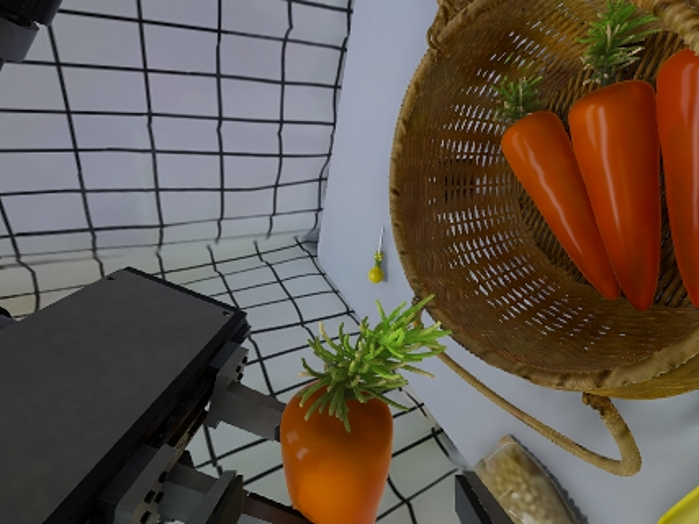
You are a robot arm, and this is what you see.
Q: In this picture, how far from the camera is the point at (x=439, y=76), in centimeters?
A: roughly 25.5 centimeters
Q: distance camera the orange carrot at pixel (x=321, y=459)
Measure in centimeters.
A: roughly 13.8 centimeters
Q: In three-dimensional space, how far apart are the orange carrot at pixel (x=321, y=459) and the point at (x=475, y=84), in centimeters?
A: roughly 27.3 centimeters
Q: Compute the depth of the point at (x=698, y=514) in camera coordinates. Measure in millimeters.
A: roughly 259 millimeters
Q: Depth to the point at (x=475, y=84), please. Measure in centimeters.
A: roughly 28.6 centimeters
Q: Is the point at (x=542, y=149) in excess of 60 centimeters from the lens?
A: no
